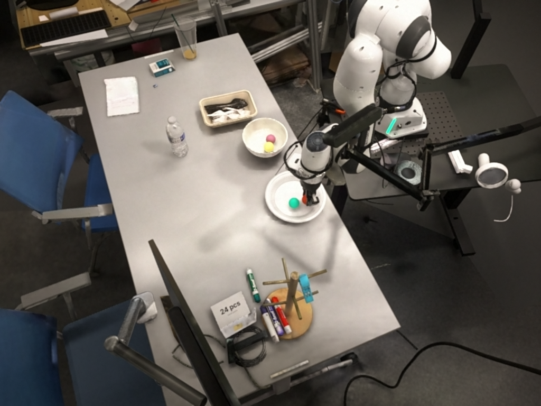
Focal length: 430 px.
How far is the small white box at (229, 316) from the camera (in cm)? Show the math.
Real span ≈ 10.8 cm
Opposite edges: (217, 323), (247, 307)
Span in pixels = √((247 − 217)² + (323 − 307)²) = 34 px
Depth = focal length × real span / span in pixels = 430 × 10.8 / 34 = 136.6 cm
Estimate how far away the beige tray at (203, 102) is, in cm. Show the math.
Real span ≈ 22.2 cm
Opposite edges: (202, 114), (254, 103)
Span in pixels = √((254 − 202)² + (114 − 103)²) = 53 px
Depth = focal length × real span / span in pixels = 430 × 22.2 / 53 = 180.1 cm
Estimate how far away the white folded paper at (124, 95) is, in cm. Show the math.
Real span ≈ 13.4 cm
Opposite edges: (106, 98), (138, 94)
Span in pixels = √((138 − 106)² + (98 − 94)²) = 32 px
Depth = focal length × real span / span in pixels = 430 × 13.4 / 32 = 180.1 cm
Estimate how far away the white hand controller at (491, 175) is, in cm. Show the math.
Real span ≈ 10.7 cm
Opposite edges: (479, 167), (503, 183)
Span in pixels = √((503 − 479)² + (183 − 167)²) = 29 px
Depth = focal length × real span / span in pixels = 430 × 10.7 / 29 = 158.7 cm
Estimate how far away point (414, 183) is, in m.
1.553
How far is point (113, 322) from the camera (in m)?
1.689
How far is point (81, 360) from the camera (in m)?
1.617
